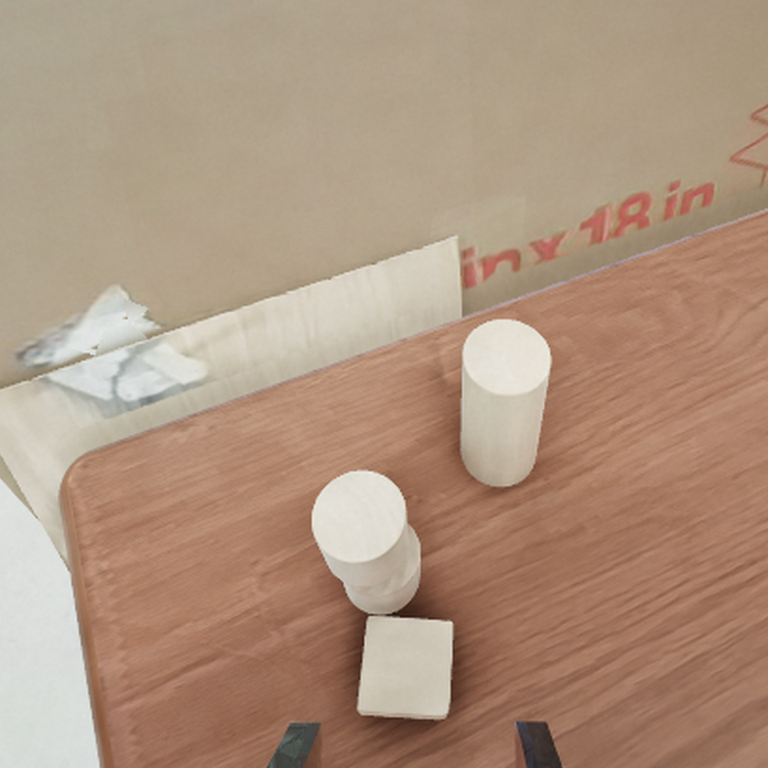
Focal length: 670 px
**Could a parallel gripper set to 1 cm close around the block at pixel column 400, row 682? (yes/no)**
no

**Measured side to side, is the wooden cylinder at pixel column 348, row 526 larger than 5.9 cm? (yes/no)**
no

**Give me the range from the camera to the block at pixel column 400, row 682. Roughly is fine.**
Roughly 22 cm from the viewpoint.

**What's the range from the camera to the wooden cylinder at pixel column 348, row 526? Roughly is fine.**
20 cm or so.

